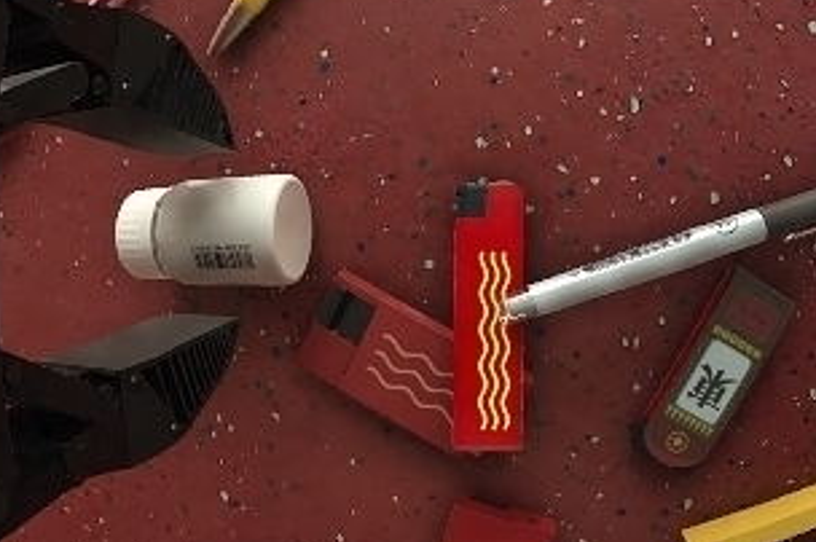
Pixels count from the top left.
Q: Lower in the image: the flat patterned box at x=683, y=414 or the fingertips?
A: The flat patterned box at x=683, y=414
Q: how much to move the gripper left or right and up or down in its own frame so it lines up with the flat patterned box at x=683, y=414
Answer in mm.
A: Right by 147 millimetres, down by 56 millimetres
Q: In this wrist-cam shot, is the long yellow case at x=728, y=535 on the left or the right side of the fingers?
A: Right
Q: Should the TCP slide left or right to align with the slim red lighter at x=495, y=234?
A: Right
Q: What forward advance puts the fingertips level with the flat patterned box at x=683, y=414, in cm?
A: 1.2 centimetres
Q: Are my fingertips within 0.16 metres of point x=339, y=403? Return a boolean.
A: True
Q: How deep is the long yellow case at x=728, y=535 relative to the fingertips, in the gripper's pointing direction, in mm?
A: 10 millimetres
